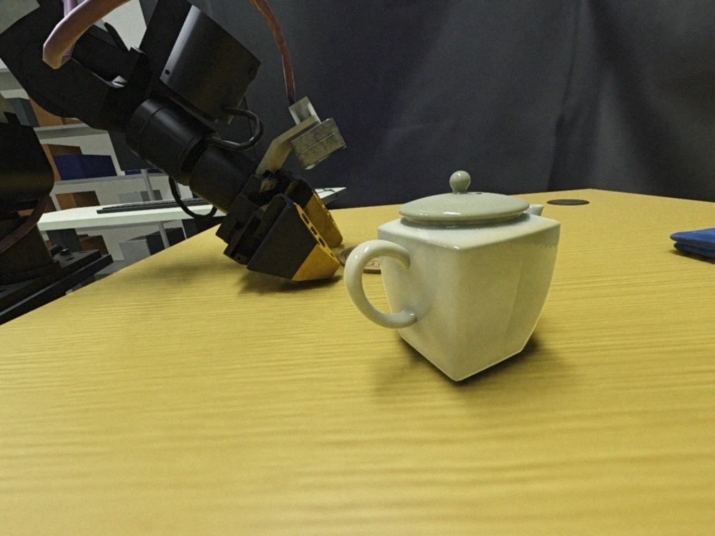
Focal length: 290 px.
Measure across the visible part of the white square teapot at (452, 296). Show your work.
Real size ~ 8.1 cm
Opposite edges: (354, 306), (550, 287)
Apparent size = sqrt((550 - 354)**2 + (306 - 287)**2) = 197 px
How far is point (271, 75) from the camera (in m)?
1.091
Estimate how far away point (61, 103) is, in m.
0.213
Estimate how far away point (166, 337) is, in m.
0.181
